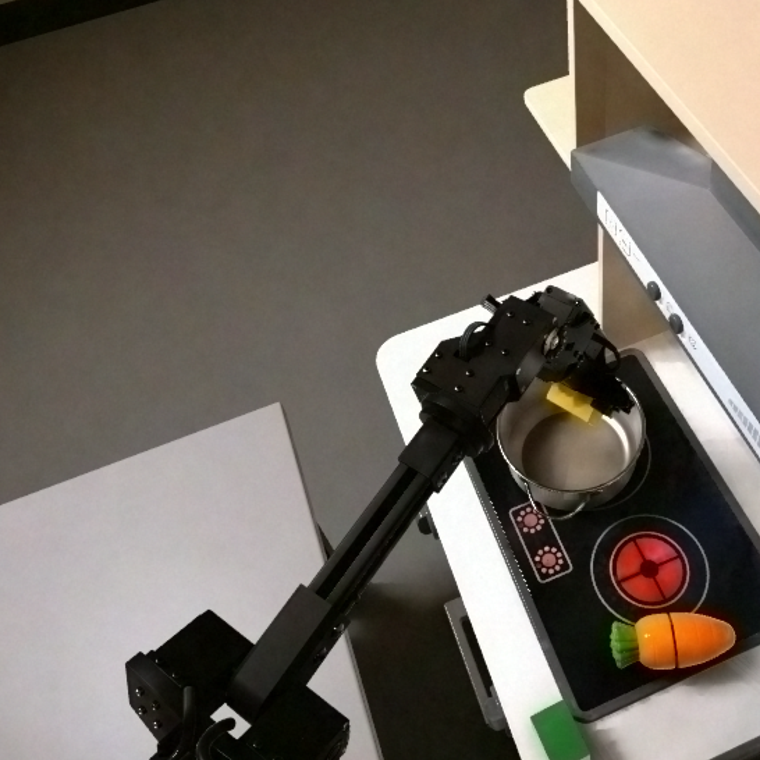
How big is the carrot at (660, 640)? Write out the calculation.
Real size ≈ 8.8 cm
Opposite edges: (611, 640), (734, 640)
Size in the image = 734 − 611 = 123 px
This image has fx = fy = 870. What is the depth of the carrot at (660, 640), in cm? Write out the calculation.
Distance from the camera = focal length × real size / size in the image = 870 × 8.8 / 123 = 62.2 cm
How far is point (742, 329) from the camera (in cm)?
45.8
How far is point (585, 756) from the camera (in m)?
0.573
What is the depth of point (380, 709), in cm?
115.9
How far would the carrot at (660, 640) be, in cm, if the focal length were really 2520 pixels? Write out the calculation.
Distance from the camera = focal length × real size / size in the image = 2520 × 8.8 / 123 = 180.3 cm
